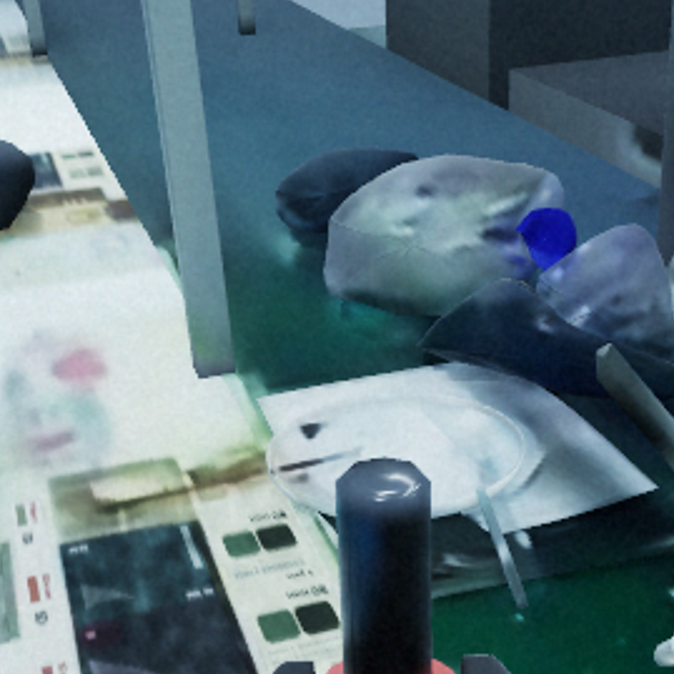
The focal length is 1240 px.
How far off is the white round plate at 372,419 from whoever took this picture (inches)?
48
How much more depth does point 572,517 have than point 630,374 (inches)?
16
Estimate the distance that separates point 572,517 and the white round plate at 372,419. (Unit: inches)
10
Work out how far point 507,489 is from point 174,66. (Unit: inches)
20
